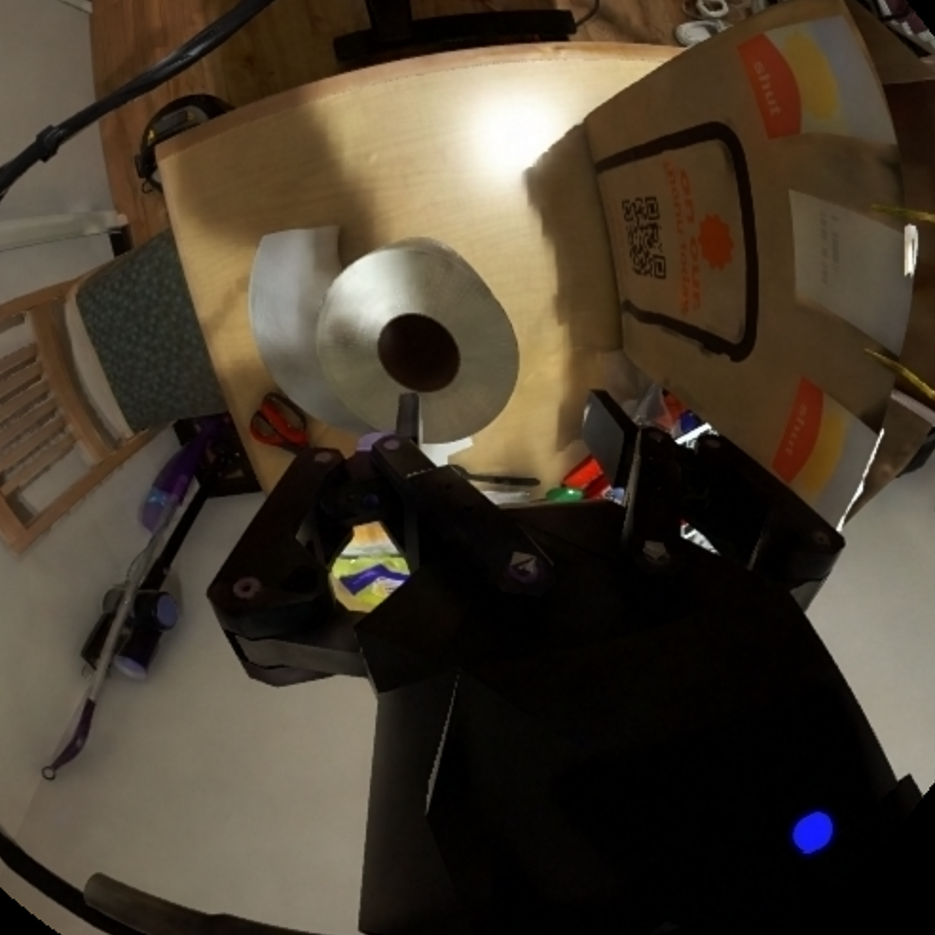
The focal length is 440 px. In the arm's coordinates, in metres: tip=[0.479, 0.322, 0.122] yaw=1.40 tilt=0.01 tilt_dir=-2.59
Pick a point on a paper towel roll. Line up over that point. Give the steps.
Paper towel roll: pixel (465, 385)
Where the gripper would land: (482, 357)
Error right in the picture ≈ -0.008 m
Error up in the picture ≈ -0.017 m
Picture right, in the arm's axes = (cos(yaw), sin(yaw)) = (cos(1.40), sin(1.40)) = (0.170, 0.985)
Picture up, in the arm's axes = (-sin(yaw), cos(yaw)) = (-0.985, 0.170)
Move = error right * picture right + error up * picture up = -0.008 * (0.170, 0.985) + (-0.017) * (-0.985, 0.170) = (0.015, -0.011) m
Goal = tip + move = (0.479, 0.322) + (0.015, -0.011) = (0.494, 0.311) m
Distance to move = sqrt(0.015^2 + (-0.011)^2) = 0.019 m
Lined up to begin with (within 0.02 m)? 0.019 < 0.02, so yes
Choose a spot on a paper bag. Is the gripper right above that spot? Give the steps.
Paper bag: pixel (810, 270)
Where the gripper would land: (482, 357)
Error right in the picture ≈ 0.192 m
Error up in the picture ≈ 0.066 m
Picture right, in the arm's axes = (cos(yaw), sin(yaw)) = (cos(1.40), sin(1.40)) = (0.170, 0.985)
Picture up, in the arm's axes = (-sin(yaw), cos(yaw)) = (-0.985, 0.170)
Move = error right * picture right + error up * picture up = 0.192 * (0.170, 0.985) + 0.066 * (-0.985, 0.170) = (-0.032, 0.200) m
Goal = tip + move = (0.479, 0.322) + (-0.032, 0.200) = (0.447, 0.522) m
Distance to move = sqrt((-0.032)^2 + 0.200^2) = 0.203 m
Lined up (within 0.02 m)? 0.203 >= 0.02, so no
